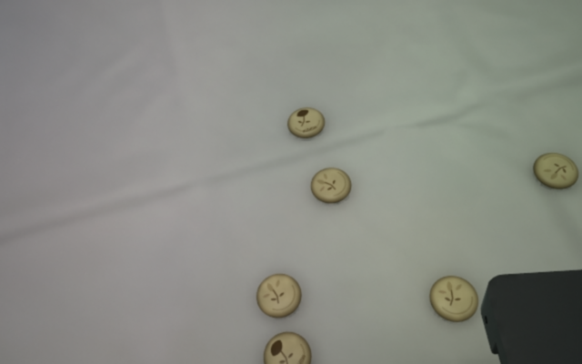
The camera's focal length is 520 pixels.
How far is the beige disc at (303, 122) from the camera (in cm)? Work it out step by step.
True size ≈ 2.5 cm
Opposite edges: (287, 122), (324, 122)
Apparent size = 324 − 287 = 37 px
Distance from the camera = focal length × true size / apparent size = 520 × 2.5 / 37 = 35.1 cm
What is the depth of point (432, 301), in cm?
27.5
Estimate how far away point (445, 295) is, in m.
0.275
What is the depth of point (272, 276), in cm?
29.2
